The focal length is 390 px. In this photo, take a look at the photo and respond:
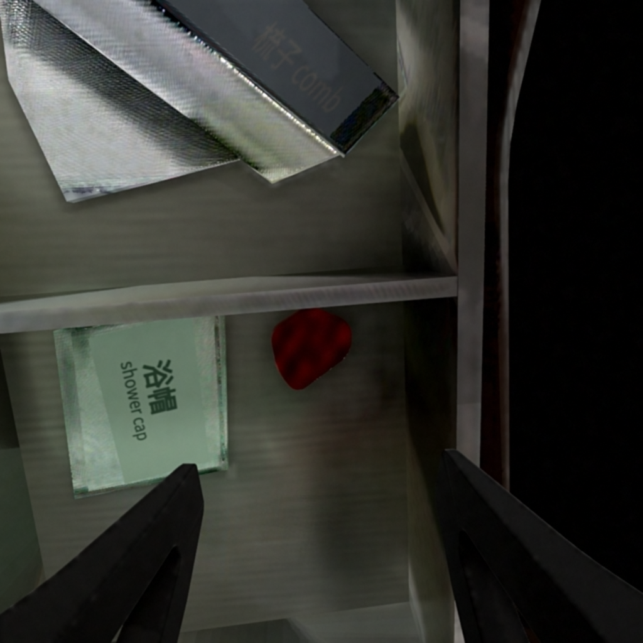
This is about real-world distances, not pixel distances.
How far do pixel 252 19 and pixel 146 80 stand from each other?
0.053 m

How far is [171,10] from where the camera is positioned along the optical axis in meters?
0.156

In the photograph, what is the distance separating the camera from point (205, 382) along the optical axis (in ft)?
0.681

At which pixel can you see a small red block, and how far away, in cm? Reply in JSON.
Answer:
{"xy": [296, 349], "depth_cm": 20.0}

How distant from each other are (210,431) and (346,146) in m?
0.159

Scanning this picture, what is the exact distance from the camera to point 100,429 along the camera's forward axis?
0.207 meters

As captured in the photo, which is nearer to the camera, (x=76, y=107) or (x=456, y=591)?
(x=456, y=591)

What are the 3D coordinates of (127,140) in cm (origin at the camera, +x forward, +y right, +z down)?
(18.3, -9.0, -8.4)

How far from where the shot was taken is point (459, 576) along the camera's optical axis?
7.2cm

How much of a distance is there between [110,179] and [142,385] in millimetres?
102

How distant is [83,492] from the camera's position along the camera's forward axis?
0.710 ft

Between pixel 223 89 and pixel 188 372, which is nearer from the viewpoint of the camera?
pixel 223 89

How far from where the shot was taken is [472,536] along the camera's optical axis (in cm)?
6.6

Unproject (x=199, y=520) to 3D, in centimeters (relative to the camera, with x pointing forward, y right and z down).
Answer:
(8.4, -2.6, 4.3)

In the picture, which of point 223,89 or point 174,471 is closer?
point 174,471

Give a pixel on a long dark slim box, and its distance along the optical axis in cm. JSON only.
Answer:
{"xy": [302, 83], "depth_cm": 16.3}

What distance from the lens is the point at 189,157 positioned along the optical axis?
18.6cm

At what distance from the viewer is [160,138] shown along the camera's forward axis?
0.183m

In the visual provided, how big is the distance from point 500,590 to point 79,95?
23.2cm
